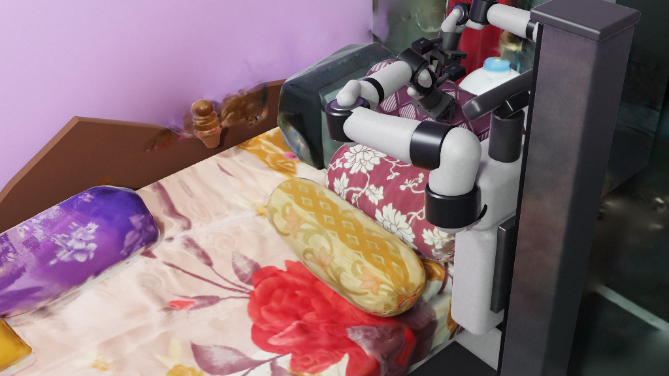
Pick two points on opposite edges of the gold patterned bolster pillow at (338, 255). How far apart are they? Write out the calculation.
Real span ≈ 20.2 cm
Edges: (321, 280), (367, 214)
Span in the image = √((367 − 321)² + (280 − 214)²) = 80 px
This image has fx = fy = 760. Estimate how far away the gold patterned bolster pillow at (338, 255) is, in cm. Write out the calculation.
Distance from the camera = focal length × real span ÷ span in the image = 760 × 20.2 ÷ 80 = 191.9 cm
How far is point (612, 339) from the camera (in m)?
2.24
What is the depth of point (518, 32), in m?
1.78
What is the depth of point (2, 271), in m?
1.81
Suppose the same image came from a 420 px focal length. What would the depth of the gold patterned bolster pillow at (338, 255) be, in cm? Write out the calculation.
Distance from the camera = focal length × real span ÷ span in the image = 420 × 20.2 ÷ 80 = 106.0 cm
